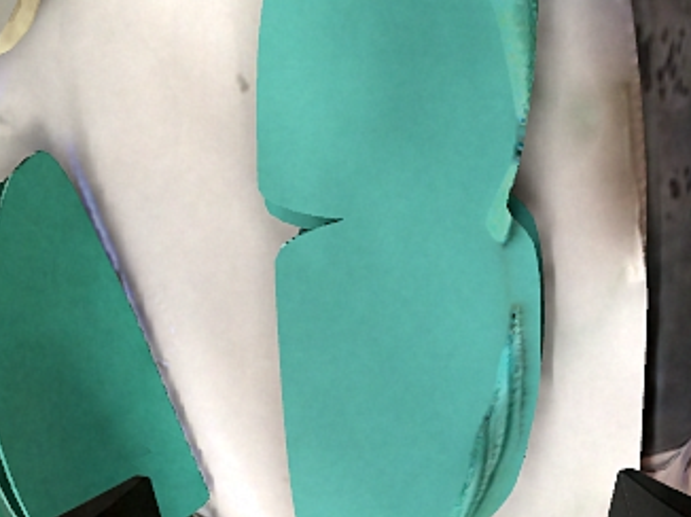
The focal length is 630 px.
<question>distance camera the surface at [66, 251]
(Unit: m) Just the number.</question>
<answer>0.162</answer>
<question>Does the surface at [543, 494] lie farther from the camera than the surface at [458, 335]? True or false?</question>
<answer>true</answer>
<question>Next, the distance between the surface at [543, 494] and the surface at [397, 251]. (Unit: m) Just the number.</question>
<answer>0.102</answer>
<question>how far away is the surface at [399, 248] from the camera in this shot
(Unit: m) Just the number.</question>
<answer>0.153</answer>
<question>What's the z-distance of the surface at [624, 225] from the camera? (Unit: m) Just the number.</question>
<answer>0.157</answer>
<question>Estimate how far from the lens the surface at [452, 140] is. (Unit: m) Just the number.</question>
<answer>0.143</answer>
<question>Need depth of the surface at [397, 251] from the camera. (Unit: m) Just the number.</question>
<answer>0.153</answer>
